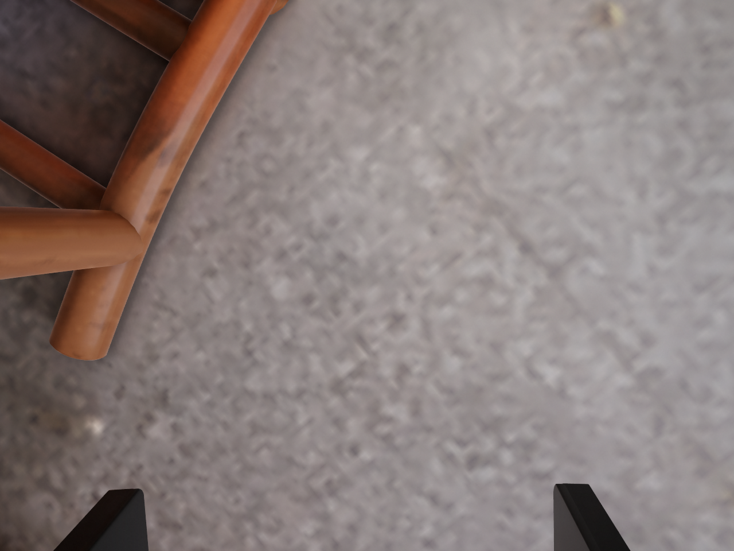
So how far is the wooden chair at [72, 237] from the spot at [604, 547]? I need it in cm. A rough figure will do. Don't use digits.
thirty-three centimetres

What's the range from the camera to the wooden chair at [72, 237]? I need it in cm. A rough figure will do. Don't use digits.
thirty-seven centimetres

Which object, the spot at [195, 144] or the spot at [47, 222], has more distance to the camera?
the spot at [195, 144]

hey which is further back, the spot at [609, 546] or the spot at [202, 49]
the spot at [202, 49]

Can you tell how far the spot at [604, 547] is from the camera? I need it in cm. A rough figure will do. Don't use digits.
twelve centimetres

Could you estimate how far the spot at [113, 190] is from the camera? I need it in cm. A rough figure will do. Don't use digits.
forty-four centimetres

